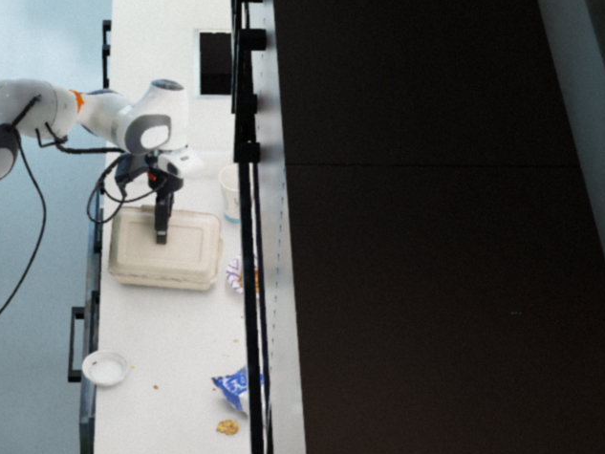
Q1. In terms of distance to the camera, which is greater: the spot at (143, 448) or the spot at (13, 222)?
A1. The spot at (13, 222).

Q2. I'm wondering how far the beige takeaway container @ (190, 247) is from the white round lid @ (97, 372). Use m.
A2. 0.33 m.

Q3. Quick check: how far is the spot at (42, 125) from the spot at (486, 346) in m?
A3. 1.68 m.

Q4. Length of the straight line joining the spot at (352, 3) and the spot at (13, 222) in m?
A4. 3.08 m.

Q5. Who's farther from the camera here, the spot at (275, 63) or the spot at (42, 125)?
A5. The spot at (42, 125).

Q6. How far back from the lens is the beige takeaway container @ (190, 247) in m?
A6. 3.69 m.

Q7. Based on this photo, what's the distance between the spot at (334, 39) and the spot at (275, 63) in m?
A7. 0.08 m.

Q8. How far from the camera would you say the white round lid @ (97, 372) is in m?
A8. 3.57 m.

